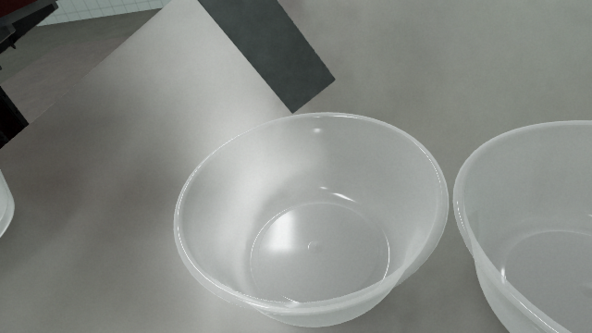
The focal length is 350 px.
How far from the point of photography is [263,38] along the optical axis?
0.145 m

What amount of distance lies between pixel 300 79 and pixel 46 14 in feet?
2.252

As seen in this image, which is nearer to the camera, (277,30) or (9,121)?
(277,30)

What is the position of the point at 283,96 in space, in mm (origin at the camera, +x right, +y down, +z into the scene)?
(-6, -31, 156)

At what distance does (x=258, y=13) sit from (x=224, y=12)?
14mm

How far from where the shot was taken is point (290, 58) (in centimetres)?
14.9

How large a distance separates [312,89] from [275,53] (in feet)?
0.073

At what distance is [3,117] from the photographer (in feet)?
2.507

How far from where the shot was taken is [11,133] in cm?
78.9

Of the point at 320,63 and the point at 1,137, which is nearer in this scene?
the point at 320,63

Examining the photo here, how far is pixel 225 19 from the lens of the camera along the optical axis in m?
0.141

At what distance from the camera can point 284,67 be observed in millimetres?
150

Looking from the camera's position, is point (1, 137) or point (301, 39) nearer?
point (301, 39)

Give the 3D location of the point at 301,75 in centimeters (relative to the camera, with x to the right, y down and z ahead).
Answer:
(0.2, -4.0, 15.2)

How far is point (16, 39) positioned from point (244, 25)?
73.9 centimetres

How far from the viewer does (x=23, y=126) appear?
30.77 inches

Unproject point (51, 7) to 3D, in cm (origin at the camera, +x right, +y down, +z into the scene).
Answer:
(-43.2, -28.0, 61.1)

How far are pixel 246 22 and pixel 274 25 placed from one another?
0.037ft

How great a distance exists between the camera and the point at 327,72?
15.2cm

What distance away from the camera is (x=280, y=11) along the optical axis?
141 millimetres

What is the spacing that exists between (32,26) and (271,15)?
70.9cm
